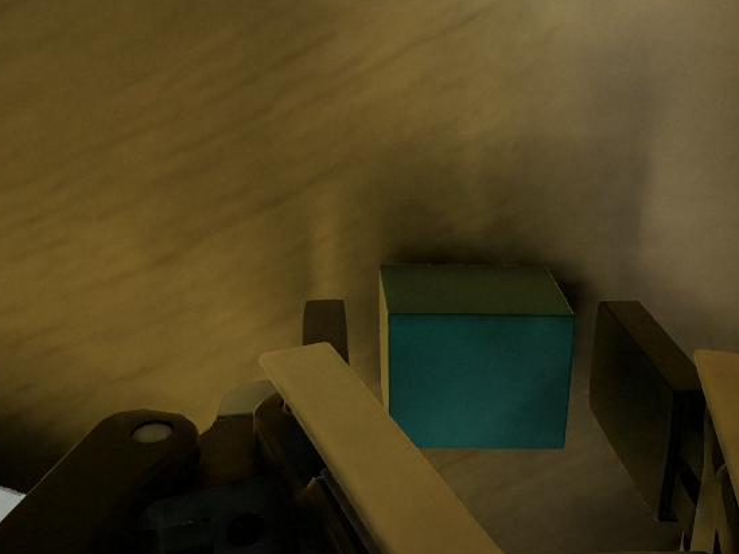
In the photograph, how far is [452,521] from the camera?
8.9cm

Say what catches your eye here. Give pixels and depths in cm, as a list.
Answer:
- teal block (450,327): 16.1 cm

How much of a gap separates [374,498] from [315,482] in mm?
11

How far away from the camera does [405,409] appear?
166 millimetres

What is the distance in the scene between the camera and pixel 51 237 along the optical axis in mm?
177

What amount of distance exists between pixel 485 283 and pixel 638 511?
0.223 feet

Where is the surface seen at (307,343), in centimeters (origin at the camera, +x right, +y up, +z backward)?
(-1.0, -1.0, -14.8)

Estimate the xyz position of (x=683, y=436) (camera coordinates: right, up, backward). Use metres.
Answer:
(0.045, -0.023, -0.136)

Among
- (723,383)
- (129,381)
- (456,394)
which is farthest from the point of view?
(129,381)

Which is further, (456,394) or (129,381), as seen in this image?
(129,381)

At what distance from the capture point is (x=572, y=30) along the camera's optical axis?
0.168m

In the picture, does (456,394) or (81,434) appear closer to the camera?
(456,394)

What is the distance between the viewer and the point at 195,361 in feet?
0.614

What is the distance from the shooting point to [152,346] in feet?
0.610

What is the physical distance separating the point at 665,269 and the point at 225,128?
0.289ft

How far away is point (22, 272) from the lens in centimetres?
17.9

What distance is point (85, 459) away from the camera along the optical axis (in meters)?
0.111

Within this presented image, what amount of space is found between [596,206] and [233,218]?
68 millimetres
